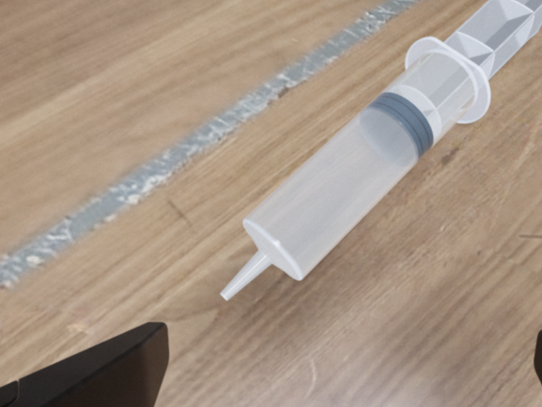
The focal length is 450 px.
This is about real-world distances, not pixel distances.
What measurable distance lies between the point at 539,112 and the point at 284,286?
216 mm

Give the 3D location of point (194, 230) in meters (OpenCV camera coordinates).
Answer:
(-0.047, 0.017, 0.290)

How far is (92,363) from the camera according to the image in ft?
0.266

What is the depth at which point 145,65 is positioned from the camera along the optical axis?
35.2cm

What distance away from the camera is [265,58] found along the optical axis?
34.5 cm

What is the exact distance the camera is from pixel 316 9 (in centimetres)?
36.2

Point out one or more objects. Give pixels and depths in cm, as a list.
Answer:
- clear syringe (333,182): 24.1 cm

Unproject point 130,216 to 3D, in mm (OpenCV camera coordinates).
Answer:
(-89, 8, 299)

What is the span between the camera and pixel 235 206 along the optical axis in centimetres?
29.4

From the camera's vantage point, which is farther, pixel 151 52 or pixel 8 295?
pixel 151 52

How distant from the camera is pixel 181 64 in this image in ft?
1.145

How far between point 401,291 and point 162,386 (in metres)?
0.144

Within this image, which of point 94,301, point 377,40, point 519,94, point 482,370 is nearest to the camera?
point 482,370

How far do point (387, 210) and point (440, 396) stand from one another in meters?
0.112

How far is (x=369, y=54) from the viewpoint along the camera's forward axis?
0.338m

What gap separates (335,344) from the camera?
0.251 m

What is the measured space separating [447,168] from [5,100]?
0.316 m

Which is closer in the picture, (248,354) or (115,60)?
(248,354)
